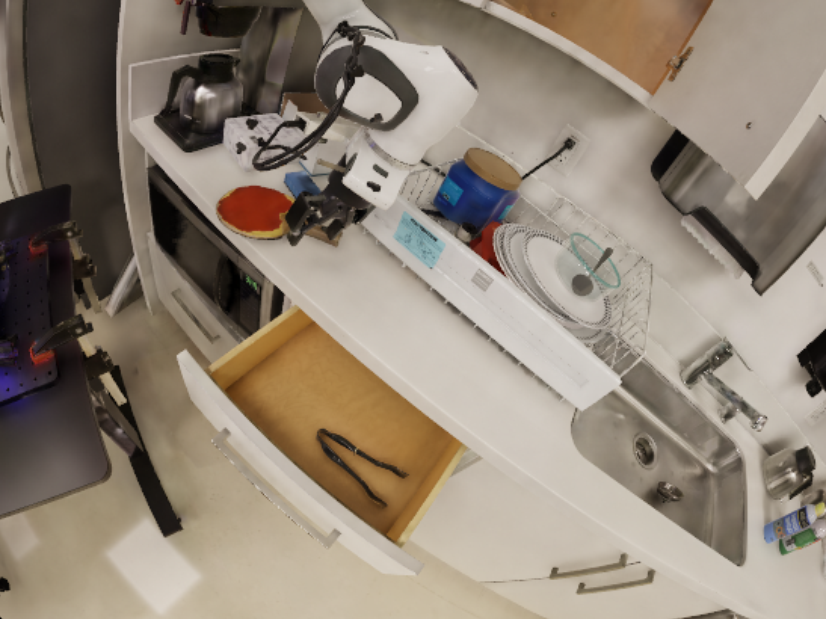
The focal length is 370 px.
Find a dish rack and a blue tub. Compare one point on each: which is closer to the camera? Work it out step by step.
Dish rack: at (526, 317), depth ≈ 56.2 cm
Blue tub: at (455, 189), depth ≈ 81.5 cm
Depths: 56.2 < 81.5
Answer: dish rack
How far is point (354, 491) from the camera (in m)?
0.54
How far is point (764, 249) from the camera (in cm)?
50.7
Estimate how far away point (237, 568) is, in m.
0.81
